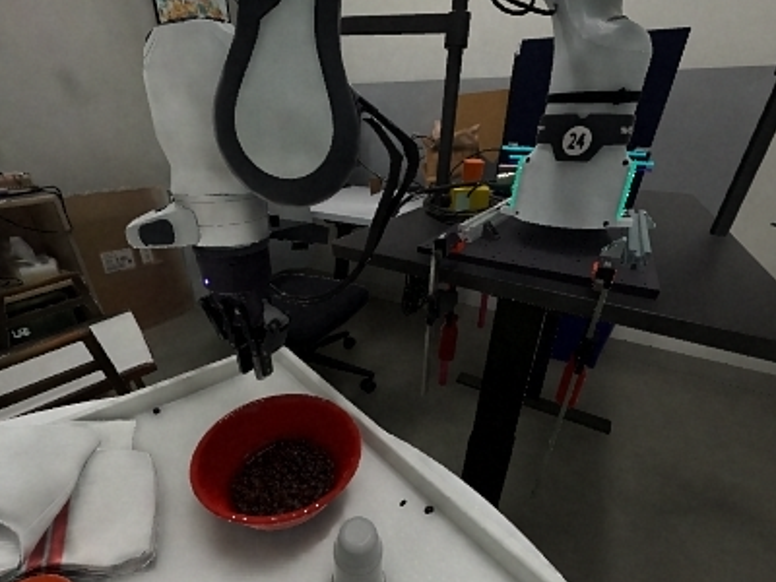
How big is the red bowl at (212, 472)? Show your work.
True size ≈ 15.9 cm
Edge pixels: (219, 516), (333, 402)
Size in the image = √((333 − 219)² + (516 − 402)²) = 161 px
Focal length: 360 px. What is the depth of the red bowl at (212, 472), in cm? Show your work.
Depth = focal length × true size / size in the image = 360 × 15.9 / 161 = 35.6 cm
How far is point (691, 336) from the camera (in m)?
0.39
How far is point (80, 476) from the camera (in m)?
0.36
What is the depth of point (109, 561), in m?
0.30
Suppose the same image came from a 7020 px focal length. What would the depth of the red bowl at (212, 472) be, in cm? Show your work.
Depth = focal length × true size / size in the image = 7020 × 15.9 / 161 = 693.3 cm
